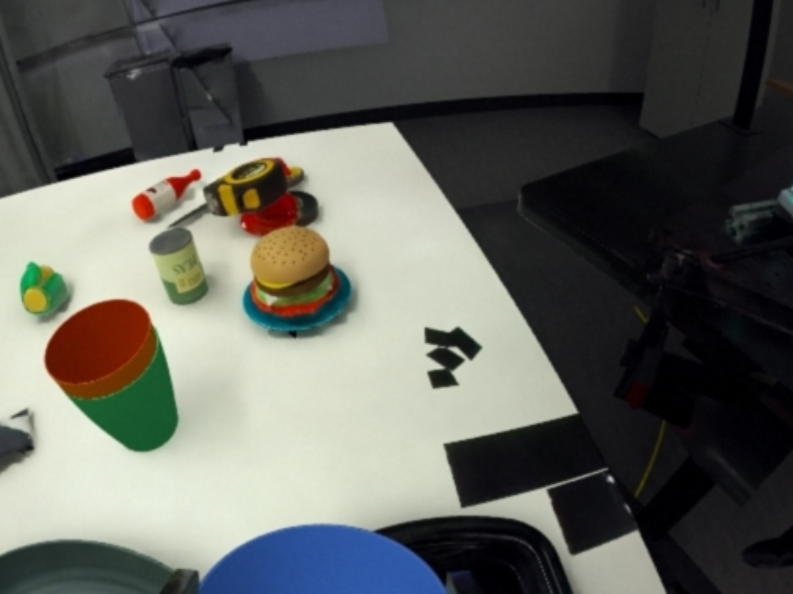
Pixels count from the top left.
I want to know how far the toy burger located at <278, 267> is from the camera. Answer: About 381 mm
Q: in the gripper's own frame, how should the end effector translate to align with the tape measure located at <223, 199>? Answer: 118 mm left, 218 mm up
How far apart are the fingertips and the orange cup located at <107, 331>? Answer: About 257 mm
Looking at the image, does the toy burger located at <278, 267> sit to the right of the end effector? (Y/N) Answer: N
How far forward, along the gripper's axis, is the tape measure from the tips of the jaws? Answer: About 363 mm
